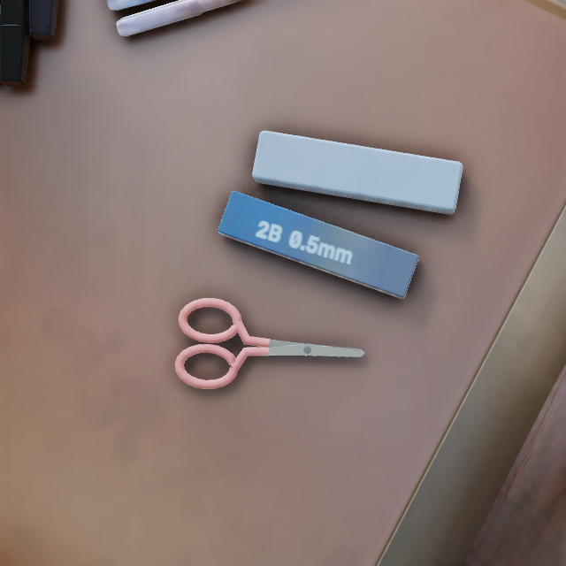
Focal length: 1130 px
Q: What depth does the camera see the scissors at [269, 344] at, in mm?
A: roughly 586 millimetres
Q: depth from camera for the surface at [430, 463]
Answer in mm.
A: roughly 579 millimetres
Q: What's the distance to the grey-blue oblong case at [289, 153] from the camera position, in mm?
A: roughly 583 millimetres
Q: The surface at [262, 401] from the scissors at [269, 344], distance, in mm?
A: roughly 30 millimetres
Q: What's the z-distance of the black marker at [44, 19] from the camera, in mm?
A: roughly 602 millimetres
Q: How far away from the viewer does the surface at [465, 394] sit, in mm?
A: roughly 580 millimetres
